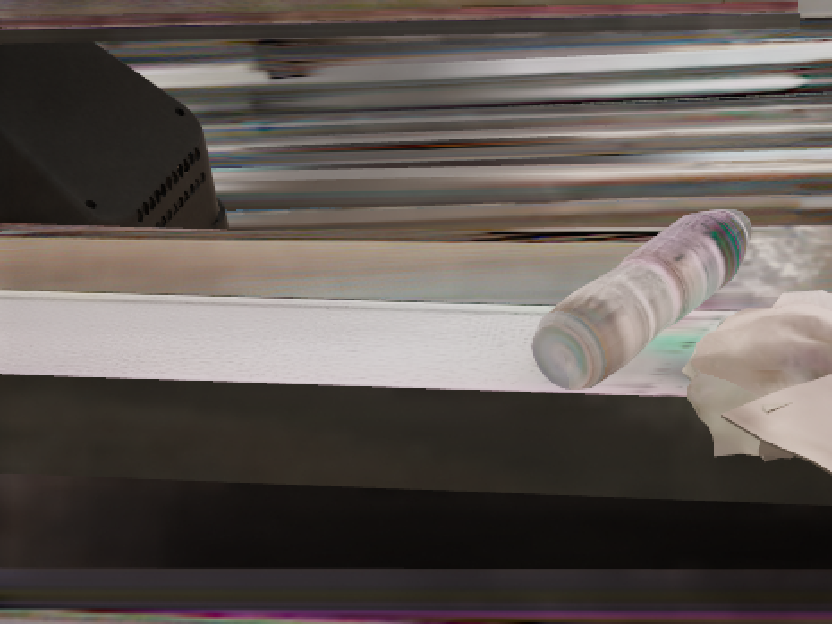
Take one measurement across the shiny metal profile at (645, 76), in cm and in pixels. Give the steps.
True span: about 6.1 cm
Opposite edges: (644, 53), (646, 99)
Apparent span = sqrt((646 - 644)^2 + (99 - 53)^2) = 46 px
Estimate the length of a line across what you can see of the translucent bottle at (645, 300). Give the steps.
True span: about 3.6 cm
Opposite edges: (620, 264), (665, 328)
Apparent span = sqrt((665 - 620)^2 + (328 - 264)^2) = 78 px
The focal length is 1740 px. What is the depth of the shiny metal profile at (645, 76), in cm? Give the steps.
Depth = focal length * true span / apparent span = 1740 * 6.1 / 46 = 230.7 cm
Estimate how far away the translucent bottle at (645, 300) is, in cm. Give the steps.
Depth = focal length * true span / apparent span = 1740 * 3.6 / 78 = 80.3 cm
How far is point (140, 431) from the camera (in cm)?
81.0
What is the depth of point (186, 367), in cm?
80.2
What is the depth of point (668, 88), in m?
2.244
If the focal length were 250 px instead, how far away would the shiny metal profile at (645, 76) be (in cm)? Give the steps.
Depth = focal length * true span / apparent span = 250 * 6.1 / 46 = 33.2 cm
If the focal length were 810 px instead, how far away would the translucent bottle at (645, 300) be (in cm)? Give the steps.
Depth = focal length * true span / apparent span = 810 * 3.6 / 78 = 37.4 cm
